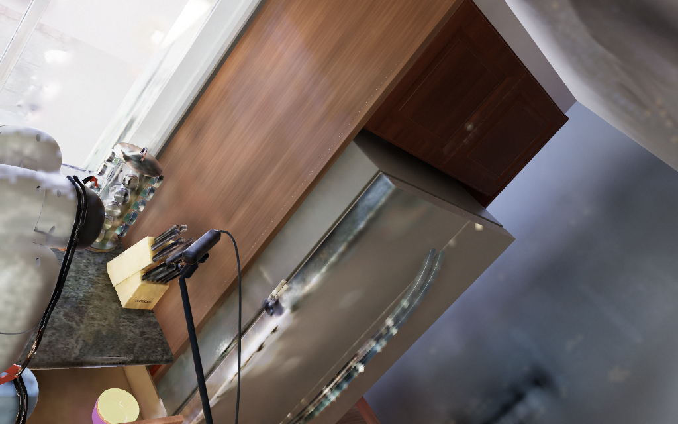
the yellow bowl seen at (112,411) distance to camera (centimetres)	155.4
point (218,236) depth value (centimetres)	131.9
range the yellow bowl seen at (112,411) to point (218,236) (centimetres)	66.1
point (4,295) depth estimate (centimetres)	73.2
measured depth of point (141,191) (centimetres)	174.8
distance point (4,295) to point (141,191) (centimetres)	104.7
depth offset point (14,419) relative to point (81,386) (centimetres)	-70.0
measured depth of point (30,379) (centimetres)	90.3
